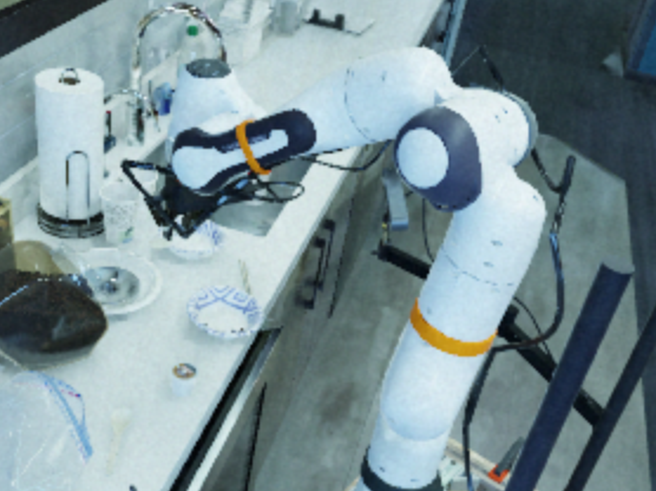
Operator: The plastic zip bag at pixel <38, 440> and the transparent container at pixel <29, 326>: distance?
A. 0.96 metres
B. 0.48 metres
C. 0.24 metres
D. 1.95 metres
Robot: C
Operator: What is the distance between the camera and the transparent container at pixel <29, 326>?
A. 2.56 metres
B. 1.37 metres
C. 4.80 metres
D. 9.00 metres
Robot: B
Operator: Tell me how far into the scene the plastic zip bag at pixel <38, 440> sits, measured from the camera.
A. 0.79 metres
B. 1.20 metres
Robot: B
